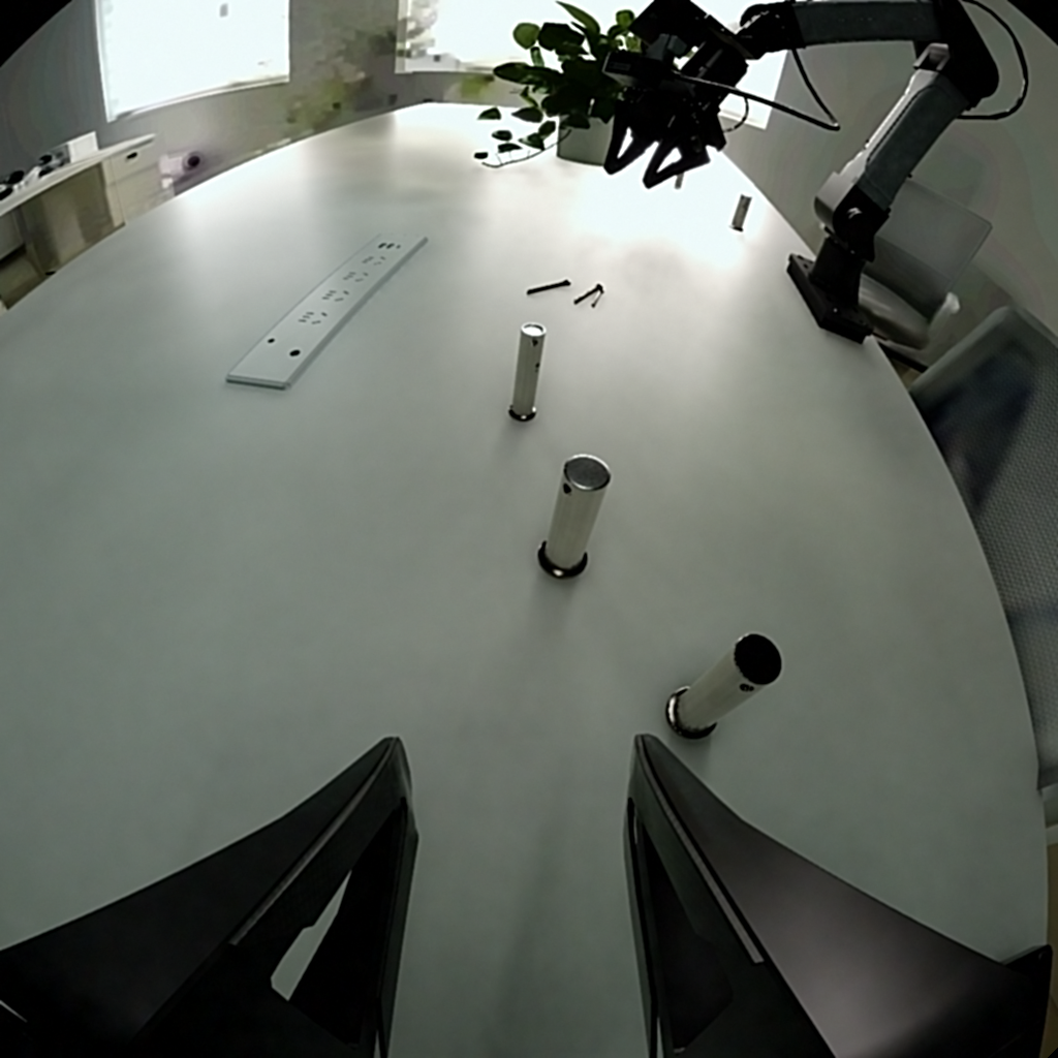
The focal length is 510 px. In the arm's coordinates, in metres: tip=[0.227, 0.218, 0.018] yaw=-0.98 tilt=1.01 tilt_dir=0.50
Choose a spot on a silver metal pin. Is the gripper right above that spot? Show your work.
Silver metal pin: at (574, 509)
Spot straight below the gripper: (489, 816)
Gap right in the image ≈ 0.032 m
Gap up in the image ≈ 0.117 m
Image right, in the arm's axes = (cos(yaw), sin(yaw)) = (cos(-0.98), sin(-0.98)) = (0.557, -0.830)
Image up, in the arm's axes = (-sin(yaw), cos(yaw)) = (0.830, 0.557)
Move = gap right × image right + gap up × image up = 0.032 × (0.557, -0.830) + 0.117 × (0.830, 0.557) = (0.115, 0.039) m
Goal = tip + move = (0.227, 0.218) + (0.115, 0.039) = (0.342, 0.257) m
Distance to move = √(0.115² + 0.039²) = 0.121 m
Lined up (within 0.02 m)? 0.121 ≥ 0.02, so no
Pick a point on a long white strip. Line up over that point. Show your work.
Long white strip: at (298, 350)
Spot straight below the gripper: (489, 816)
Gap right in the image ≈ -0.154 m
Gap up in the image ≈ 0.297 m
Image right, in the arm's axes = (cos(yaw), sin(yaw)) = (cos(-0.98), sin(-0.98)) = (0.557, -0.830)
Image up, in the arm's axes = (-sin(yaw), cos(yaw)) = (0.830, 0.557)
Move = gap right × image right + gap up × image up = -0.154 × (0.557, -0.830) + 0.297 × (0.830, 0.557) = (0.161, 0.293) m
Goal = tip + move = (0.227, 0.218) + (0.161, 0.293) = (0.388, 0.511) m
Distance to move = √(0.161² + 0.293²) = 0.334 m
Lined up already (within 0.02 m)? 0.334 ≥ 0.02, so no
